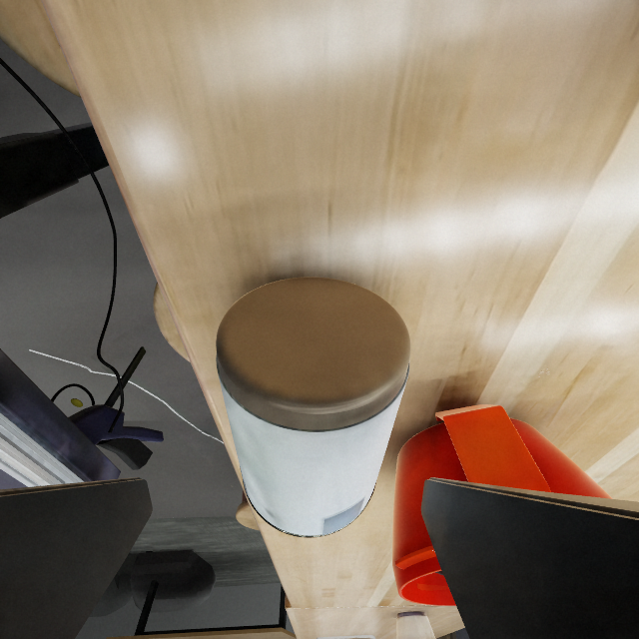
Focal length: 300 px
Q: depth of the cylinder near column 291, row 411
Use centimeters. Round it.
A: Looks like 8cm.
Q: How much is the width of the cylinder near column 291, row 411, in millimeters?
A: Around 60mm, I'd say.
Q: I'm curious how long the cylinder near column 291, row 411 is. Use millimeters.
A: About 112mm, I think.
